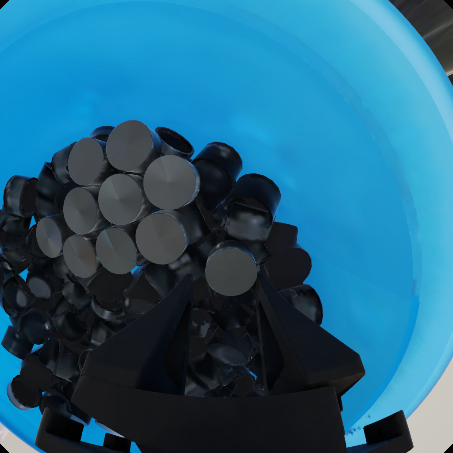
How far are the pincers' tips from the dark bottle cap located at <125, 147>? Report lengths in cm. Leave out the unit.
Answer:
9.2
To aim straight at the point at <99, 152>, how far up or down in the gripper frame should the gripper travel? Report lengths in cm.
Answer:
7.3 up
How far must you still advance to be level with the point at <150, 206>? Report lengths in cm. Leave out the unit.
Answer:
2.2
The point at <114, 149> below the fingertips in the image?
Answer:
no
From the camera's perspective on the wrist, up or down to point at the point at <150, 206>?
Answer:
up
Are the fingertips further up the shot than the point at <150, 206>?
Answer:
no
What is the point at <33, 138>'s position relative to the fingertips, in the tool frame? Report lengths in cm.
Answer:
13.0 left, then 9.1 up, then 2.6 forward
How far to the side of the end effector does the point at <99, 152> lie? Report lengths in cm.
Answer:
6.8 left
